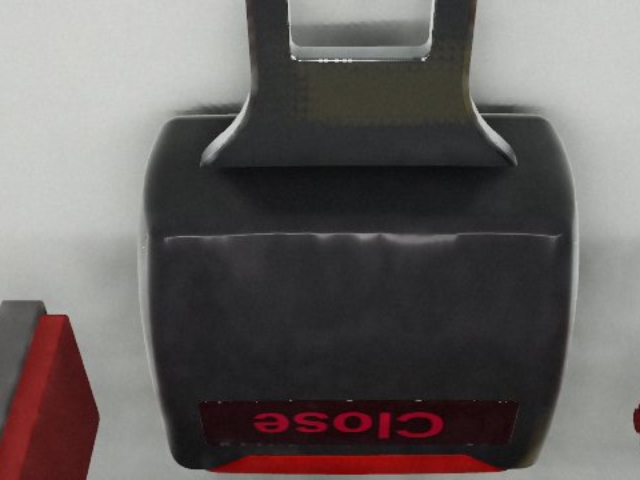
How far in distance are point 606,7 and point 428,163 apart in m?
0.027

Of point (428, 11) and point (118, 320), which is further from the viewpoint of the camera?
point (118, 320)

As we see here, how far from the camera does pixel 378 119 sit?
9.1cm

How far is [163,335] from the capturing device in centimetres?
9.5

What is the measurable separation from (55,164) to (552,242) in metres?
0.064

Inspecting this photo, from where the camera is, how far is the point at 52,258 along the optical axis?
0.126 metres

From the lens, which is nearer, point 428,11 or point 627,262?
point 428,11

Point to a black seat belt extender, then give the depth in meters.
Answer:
(268,311), 0.093 meters

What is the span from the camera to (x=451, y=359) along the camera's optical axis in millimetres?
96

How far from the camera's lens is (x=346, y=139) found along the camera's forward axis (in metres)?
0.093

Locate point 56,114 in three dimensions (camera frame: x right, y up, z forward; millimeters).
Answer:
(-32, 15, 109)

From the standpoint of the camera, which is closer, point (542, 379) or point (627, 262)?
point (542, 379)

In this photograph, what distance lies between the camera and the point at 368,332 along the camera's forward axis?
94mm

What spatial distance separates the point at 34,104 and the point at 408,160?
0.047 metres

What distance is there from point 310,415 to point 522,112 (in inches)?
1.75

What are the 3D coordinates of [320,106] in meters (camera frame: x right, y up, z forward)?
(0.000, 0.014, 0.090)

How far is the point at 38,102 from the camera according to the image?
0.108 meters

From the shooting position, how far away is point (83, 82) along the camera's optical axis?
0.347ft
